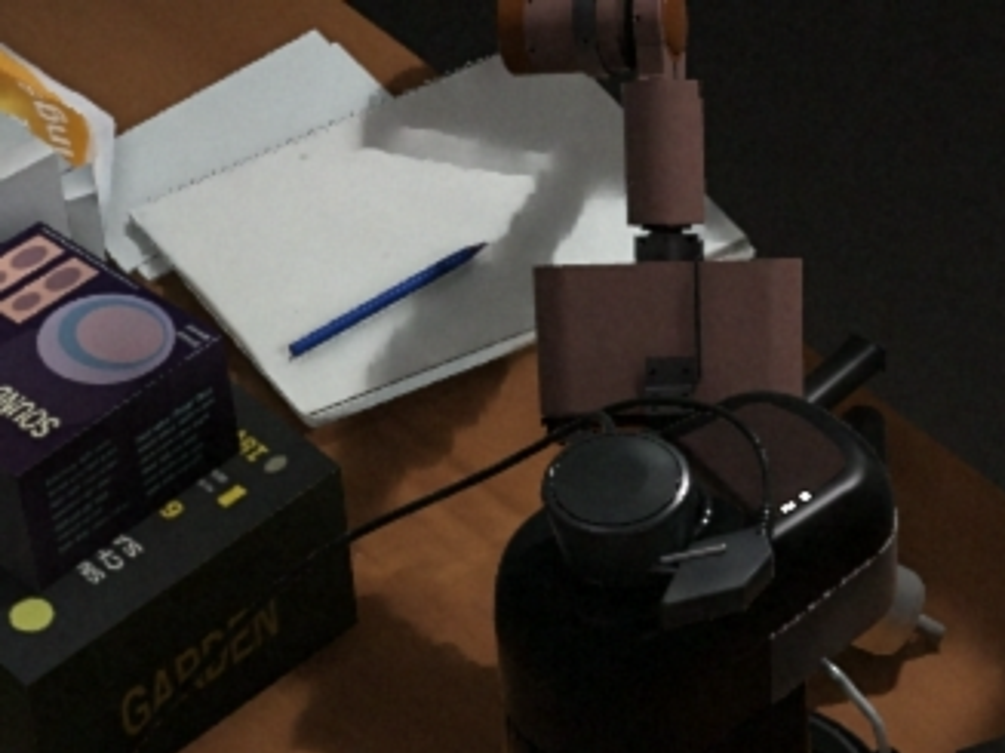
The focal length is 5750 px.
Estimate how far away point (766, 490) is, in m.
2.935
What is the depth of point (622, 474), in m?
2.897
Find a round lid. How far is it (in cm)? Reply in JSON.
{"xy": [597, 484], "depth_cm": 289.3}
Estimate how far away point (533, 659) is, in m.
2.929
